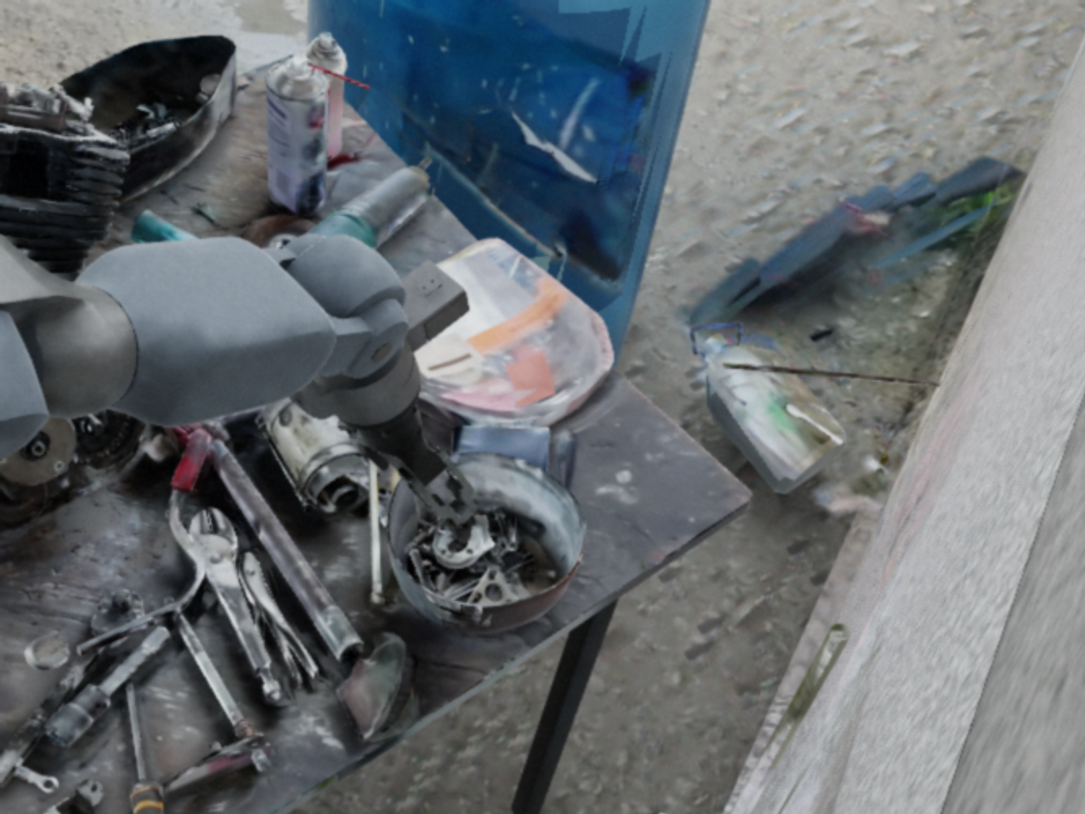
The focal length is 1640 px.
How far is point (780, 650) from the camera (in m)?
2.521
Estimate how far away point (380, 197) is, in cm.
178.2
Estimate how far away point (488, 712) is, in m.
2.352
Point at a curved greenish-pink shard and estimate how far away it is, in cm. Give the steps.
Pixel: (382, 681)
Edge pixels: (350, 720), (404, 642)
Size in pixels = √((404 − 350)² + (720 − 642)²) = 95 px
True size ≈ 8.5 cm
Depth = focal length × true size ÷ size in pixels = 1640 × 8.5 ÷ 95 = 146.7 cm
